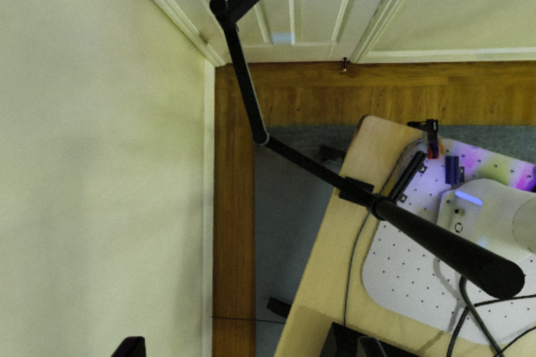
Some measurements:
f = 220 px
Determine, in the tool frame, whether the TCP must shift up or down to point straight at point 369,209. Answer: down
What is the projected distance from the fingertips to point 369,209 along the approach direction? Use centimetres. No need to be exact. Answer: 29
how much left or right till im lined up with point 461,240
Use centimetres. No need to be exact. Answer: 17 right
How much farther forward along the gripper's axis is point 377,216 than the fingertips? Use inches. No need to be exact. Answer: 11
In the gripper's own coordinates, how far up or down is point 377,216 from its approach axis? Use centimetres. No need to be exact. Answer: 4 down
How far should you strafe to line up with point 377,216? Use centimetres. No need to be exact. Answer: 19 right
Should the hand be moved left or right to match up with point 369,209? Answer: right
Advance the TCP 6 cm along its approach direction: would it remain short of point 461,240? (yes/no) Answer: Yes.
